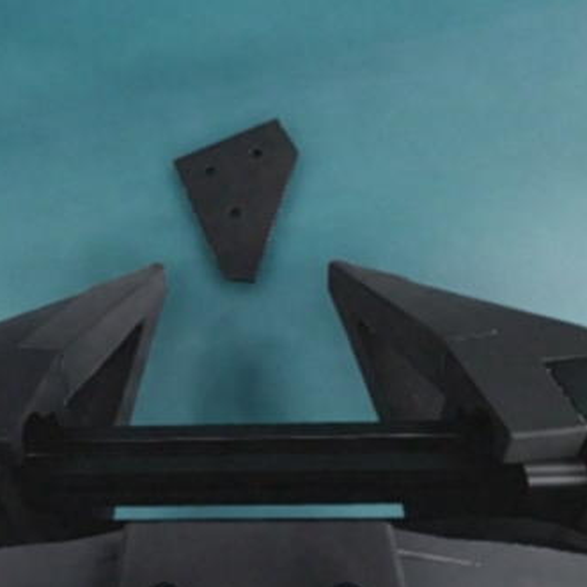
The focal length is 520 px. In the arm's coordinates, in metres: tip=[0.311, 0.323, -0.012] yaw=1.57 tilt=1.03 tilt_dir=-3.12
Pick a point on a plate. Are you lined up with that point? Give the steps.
Plate: at (243, 252)
Spot straight below the gripper: (251, 311)
Gap right in the picture ≈ -0.002 m
Gap up in the picture ≈ 0.022 m
Picture right, in the arm's axes = (cos(yaw), sin(yaw)) = (cos(1.57), sin(1.57)) = (0.001, 1.000)
Picture up, in the arm's axes = (-sin(yaw), cos(yaw)) = (-1.000, 0.001)
Move = gap right × picture right + gap up × picture up = -0.002 × (0.001, 1.000) + 0.022 × (-1.000, 0.001) = (-0.022, -0.002) m
Target = tip + move = (0.311, 0.323) + (-0.022, -0.002) = (0.289, 0.321) m
Length of the move = √((-0.022)² + (-0.002)²) = 0.022 m
Lined up (within 0.02 m)? 0.022 ≥ 0.02, so no
